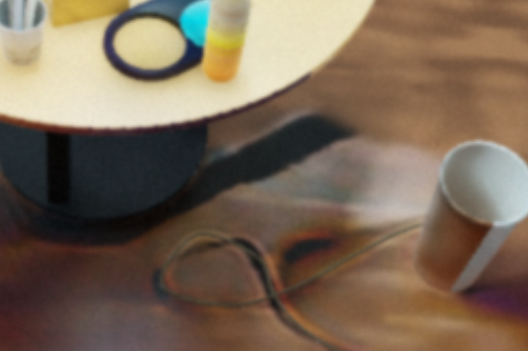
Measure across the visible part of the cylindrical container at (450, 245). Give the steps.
Actual size ≈ 17.6 cm
Edges: (435, 190), (502, 244)
Size in the image = √((502 − 435)² + (244 − 190)²) = 86 px
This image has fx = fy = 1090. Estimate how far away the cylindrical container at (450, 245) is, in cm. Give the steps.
Distance = focal length × actual size / size in the image = 1090 × 17.6 / 86 = 223.1 cm
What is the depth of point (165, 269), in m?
2.33
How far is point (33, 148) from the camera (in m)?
2.45
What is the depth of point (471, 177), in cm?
233.8
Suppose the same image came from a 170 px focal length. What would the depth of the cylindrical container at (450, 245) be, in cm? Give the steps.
Distance = focal length × actual size / size in the image = 170 × 17.6 / 86 = 34.8 cm
